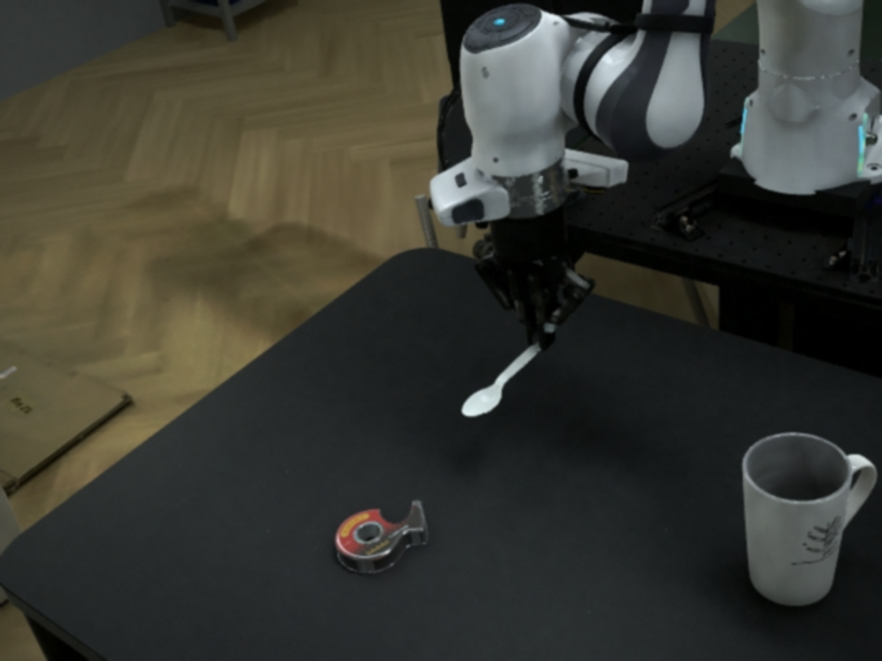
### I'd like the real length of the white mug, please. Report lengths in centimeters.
about 14.4 cm

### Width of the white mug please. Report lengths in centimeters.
about 8.6 cm

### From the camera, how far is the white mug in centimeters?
about 91.2 cm

